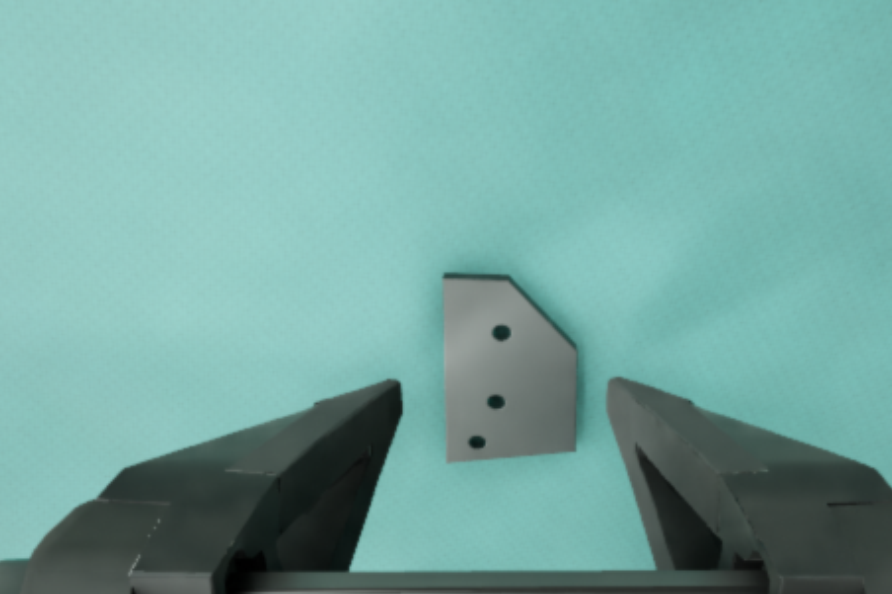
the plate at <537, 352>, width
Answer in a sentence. My estimate is 3.7 centimeters.
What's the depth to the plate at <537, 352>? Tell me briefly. Maybe 19.0 centimeters.
